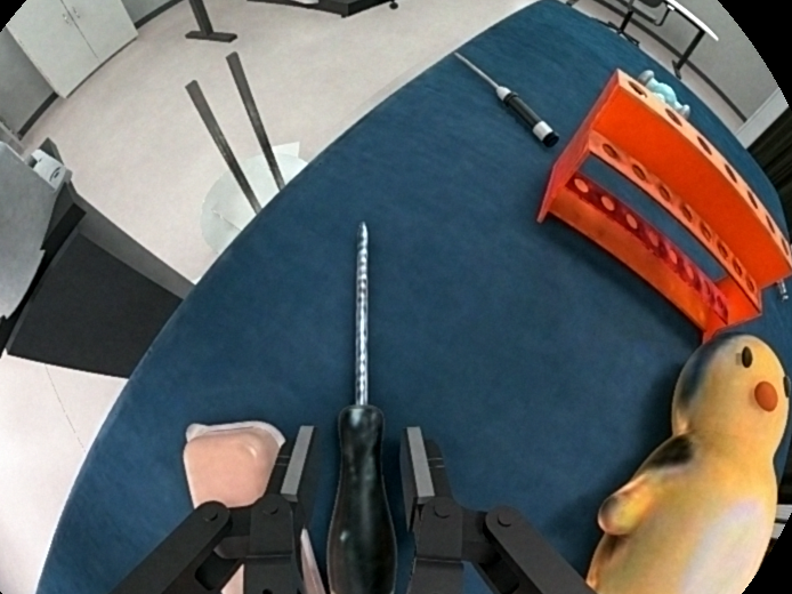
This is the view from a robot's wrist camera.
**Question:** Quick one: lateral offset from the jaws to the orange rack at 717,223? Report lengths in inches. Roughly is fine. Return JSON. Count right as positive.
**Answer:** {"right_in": 8}

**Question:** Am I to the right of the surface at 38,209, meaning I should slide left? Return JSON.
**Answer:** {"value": true}

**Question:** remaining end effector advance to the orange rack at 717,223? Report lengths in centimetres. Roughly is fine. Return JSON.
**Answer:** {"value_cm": 2}

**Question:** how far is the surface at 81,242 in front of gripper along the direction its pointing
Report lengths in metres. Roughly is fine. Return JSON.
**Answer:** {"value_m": 0.10}

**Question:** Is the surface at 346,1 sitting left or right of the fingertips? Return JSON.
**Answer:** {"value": "left"}

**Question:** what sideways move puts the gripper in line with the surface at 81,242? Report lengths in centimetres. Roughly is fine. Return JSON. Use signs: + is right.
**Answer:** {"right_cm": -24}

